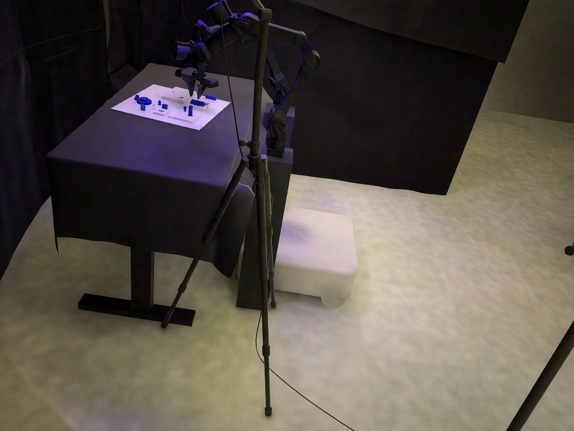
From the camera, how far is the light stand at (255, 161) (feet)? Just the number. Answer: 5.0
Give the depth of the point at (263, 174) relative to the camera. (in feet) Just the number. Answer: 5.2
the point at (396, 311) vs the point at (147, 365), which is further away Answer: point at (396, 311)
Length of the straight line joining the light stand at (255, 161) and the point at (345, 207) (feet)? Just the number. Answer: 5.7
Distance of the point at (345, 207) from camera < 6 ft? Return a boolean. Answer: false
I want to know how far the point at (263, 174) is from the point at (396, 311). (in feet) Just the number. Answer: 3.8
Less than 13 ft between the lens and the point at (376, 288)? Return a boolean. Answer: true
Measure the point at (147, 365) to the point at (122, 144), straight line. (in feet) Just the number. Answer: 2.7
